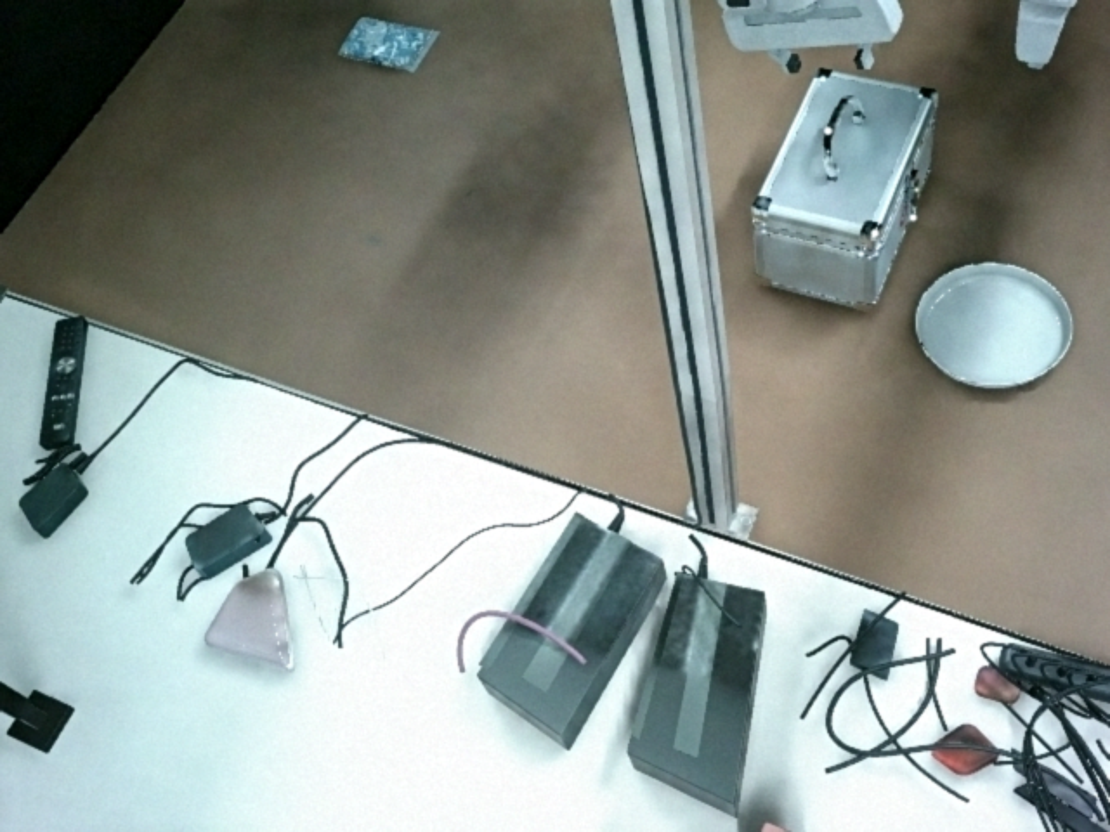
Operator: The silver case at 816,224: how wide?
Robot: 0.6 feet.
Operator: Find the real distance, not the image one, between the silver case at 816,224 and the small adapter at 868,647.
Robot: 1.6 feet.
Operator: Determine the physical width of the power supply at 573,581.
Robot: 0.4 feet.
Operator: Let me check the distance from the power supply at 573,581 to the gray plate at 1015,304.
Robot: 2.2 feet.
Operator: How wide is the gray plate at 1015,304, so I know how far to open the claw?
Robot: 0.6 feet.
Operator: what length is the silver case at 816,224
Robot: 0.9 feet.
